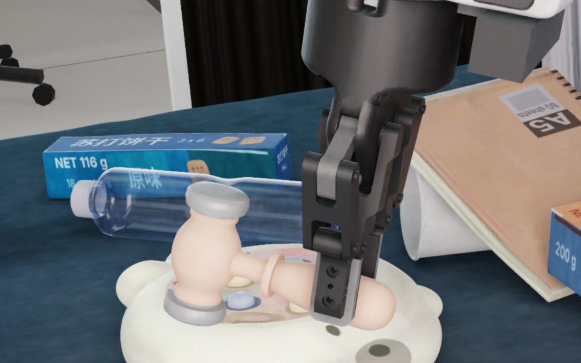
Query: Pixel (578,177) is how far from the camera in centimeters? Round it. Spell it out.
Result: One hundred thirty-two centimetres
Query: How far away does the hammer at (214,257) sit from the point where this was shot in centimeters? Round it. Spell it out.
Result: Ninety centimetres
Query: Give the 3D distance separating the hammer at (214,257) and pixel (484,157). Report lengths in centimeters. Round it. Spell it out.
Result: Forty-six centimetres
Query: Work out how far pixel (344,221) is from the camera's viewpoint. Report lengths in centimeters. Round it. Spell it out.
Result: Eighty-three centimetres
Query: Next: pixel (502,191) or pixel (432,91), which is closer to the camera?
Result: Pixel (432,91)
